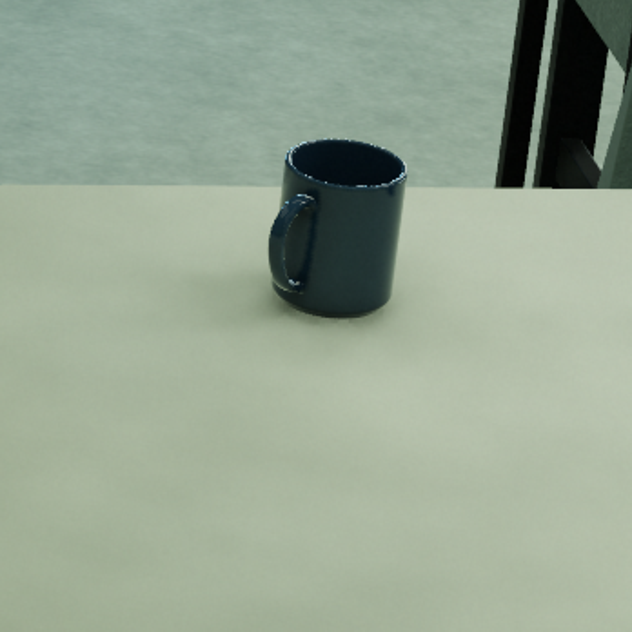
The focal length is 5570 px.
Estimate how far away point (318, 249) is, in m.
3.597
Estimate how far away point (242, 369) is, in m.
3.528
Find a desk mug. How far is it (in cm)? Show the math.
Pixel: (345, 224)
Endpoints: (324, 317), (346, 139)
Apparent size = √((346 - 324)² + (317 - 139)²) = 179 px
Real size ≈ 12.1 cm
Depth = focal length · real size / apparent size = 5570 · 12.1 / 179 = 376.5 cm
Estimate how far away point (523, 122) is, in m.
4.788
